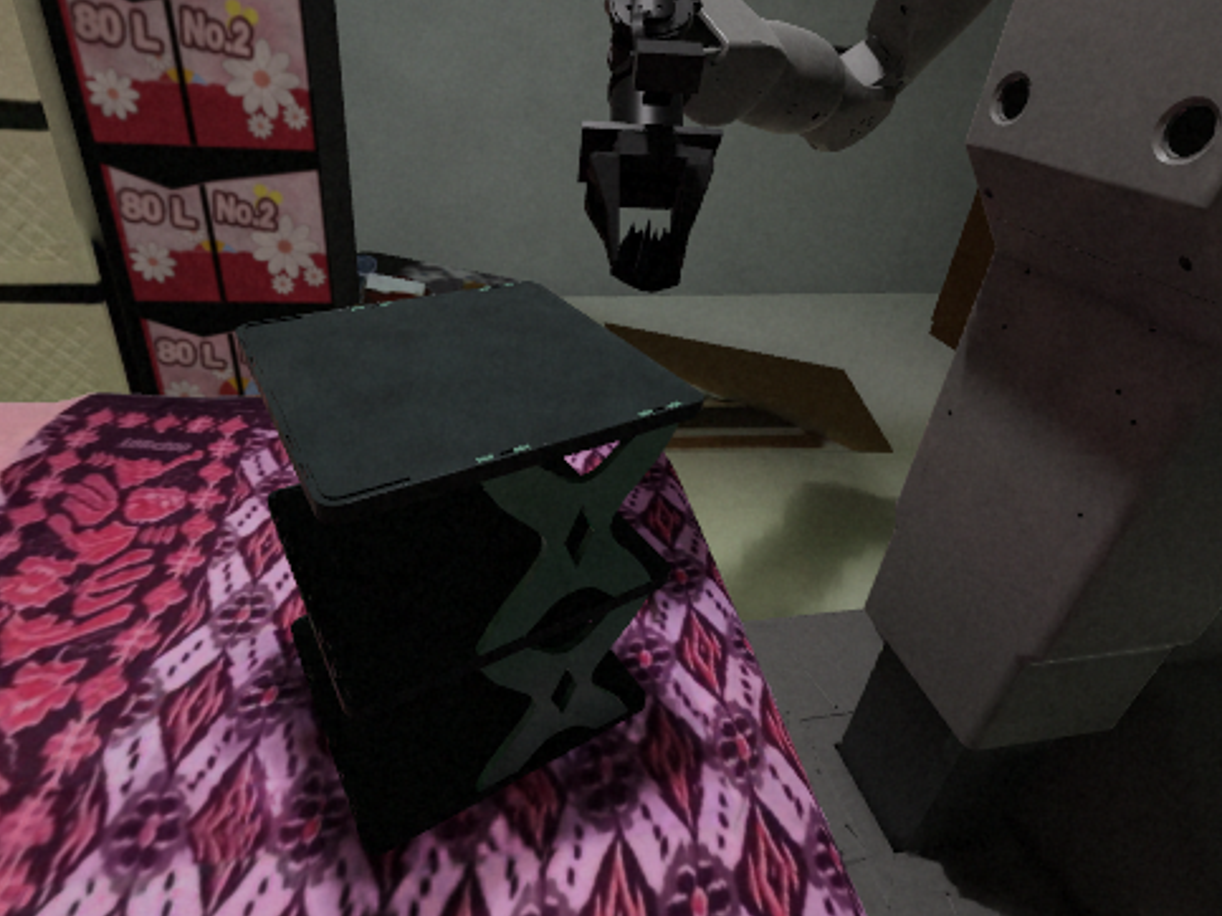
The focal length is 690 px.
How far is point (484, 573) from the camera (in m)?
0.45
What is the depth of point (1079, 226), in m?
0.43
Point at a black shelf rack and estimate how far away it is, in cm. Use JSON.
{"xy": [408, 497], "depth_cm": 31.3}
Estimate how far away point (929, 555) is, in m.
0.62
